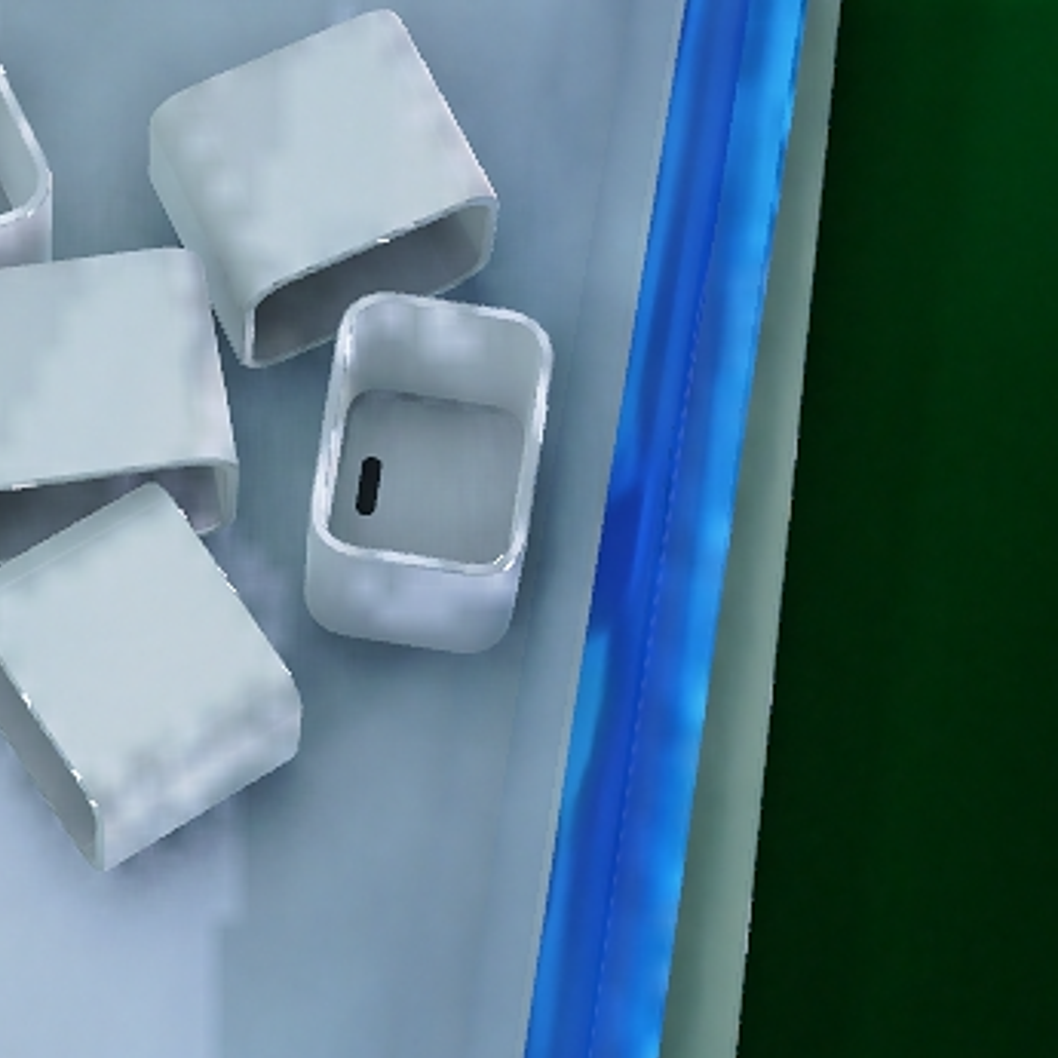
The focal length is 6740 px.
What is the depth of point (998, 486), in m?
0.95
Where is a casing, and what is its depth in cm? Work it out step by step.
Pixel: (200, 713)
Endpoints: (45, 540), (208, 806)
Size in pixels = √((208 − 45)² + (806 − 540)²) = 312 px
Real size ≈ 4.2 cm
Depth = focal length × real size / size in pixels = 6740 × 4.2 / 312 = 90.7 cm
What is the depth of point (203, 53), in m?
0.95
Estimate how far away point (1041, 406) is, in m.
0.95
